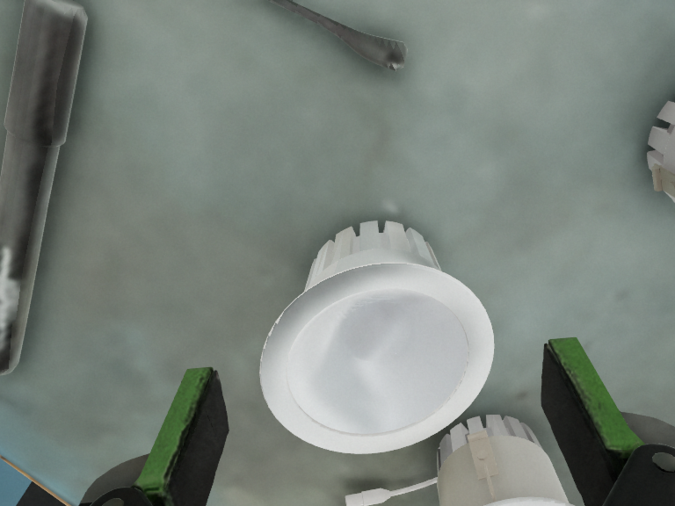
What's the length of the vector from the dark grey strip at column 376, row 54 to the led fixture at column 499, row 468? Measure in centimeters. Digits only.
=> 16.0
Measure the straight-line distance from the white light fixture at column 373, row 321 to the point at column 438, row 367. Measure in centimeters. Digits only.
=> 2.5
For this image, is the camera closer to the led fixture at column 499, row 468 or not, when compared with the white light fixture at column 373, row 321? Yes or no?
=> No.
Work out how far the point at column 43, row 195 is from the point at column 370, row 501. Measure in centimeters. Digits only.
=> 18.7
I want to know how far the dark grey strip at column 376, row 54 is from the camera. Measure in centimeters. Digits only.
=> 15.9
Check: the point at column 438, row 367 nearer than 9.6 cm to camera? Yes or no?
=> No.
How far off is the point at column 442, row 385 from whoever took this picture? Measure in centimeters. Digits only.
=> 16.0
